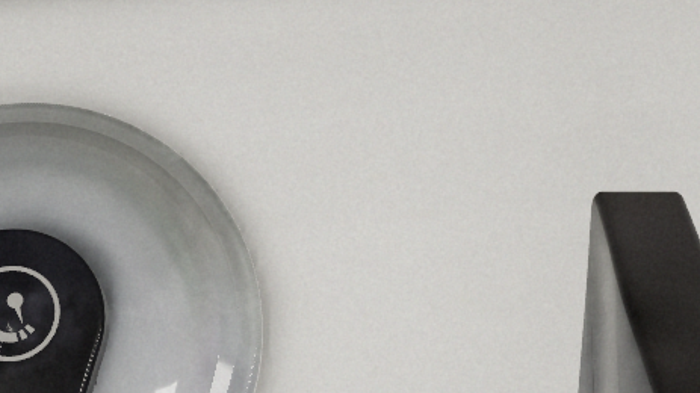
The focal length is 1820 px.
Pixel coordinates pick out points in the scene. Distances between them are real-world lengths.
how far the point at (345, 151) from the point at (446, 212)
3.3 centimetres

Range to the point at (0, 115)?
50.6 centimetres

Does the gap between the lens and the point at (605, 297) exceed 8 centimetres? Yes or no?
yes

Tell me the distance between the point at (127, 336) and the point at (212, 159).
6.0 centimetres

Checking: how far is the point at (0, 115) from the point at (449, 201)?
12.8 centimetres

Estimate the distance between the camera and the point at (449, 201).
51.2 centimetres

